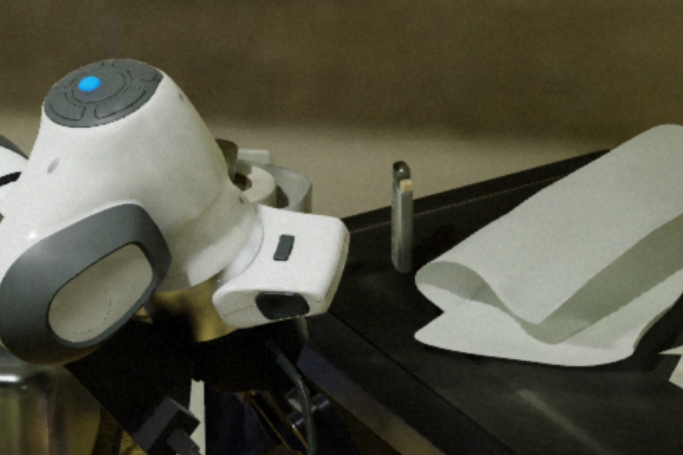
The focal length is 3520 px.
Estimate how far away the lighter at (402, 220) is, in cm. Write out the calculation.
True size ≈ 8.5 cm
Opposite edges: (402, 160), (402, 273)
Size in the image = 273 − 160 = 113 px
Depth = focal length × true size ÷ size in the image = 3520 × 8.5 ÷ 113 = 264.8 cm
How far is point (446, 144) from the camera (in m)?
2.850
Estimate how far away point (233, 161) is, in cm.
268.6
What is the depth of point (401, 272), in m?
2.569
